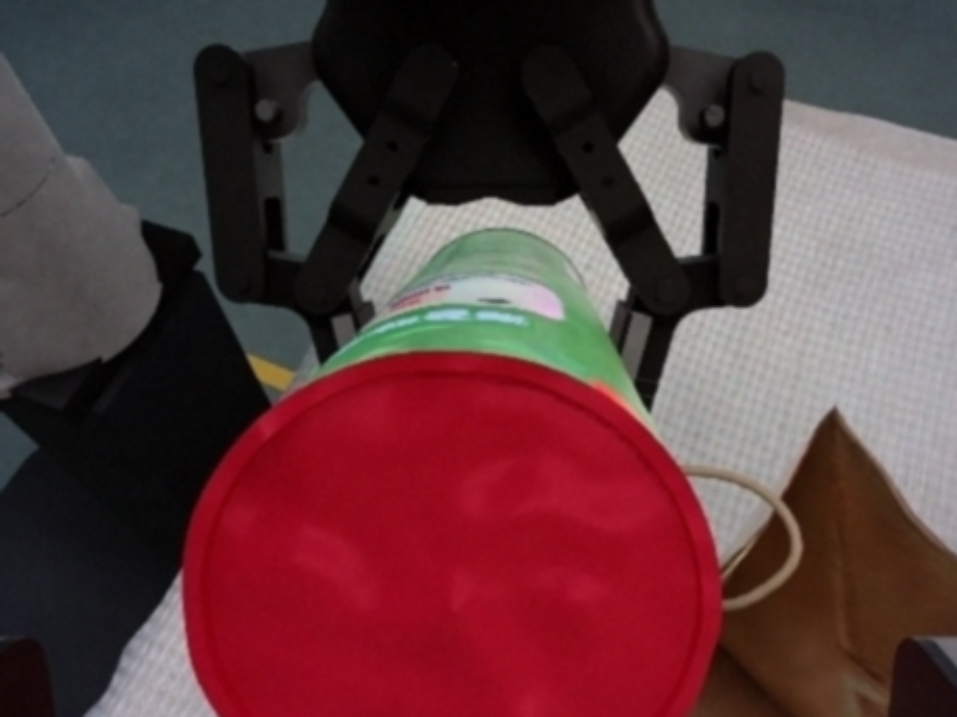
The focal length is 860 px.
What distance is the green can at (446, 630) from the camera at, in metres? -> roughly 0.105 m
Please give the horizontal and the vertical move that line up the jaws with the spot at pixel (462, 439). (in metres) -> 0.002 m to the left, 0.023 m up
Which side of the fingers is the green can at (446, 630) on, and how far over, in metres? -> 0.004 m to the left
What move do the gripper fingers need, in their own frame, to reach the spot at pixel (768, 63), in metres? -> 0.060 m to the right, 0.078 m up, 0.129 m forward
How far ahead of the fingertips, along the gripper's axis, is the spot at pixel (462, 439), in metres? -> roughly 0.014 m
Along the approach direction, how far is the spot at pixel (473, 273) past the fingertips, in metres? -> roughly 0.091 m
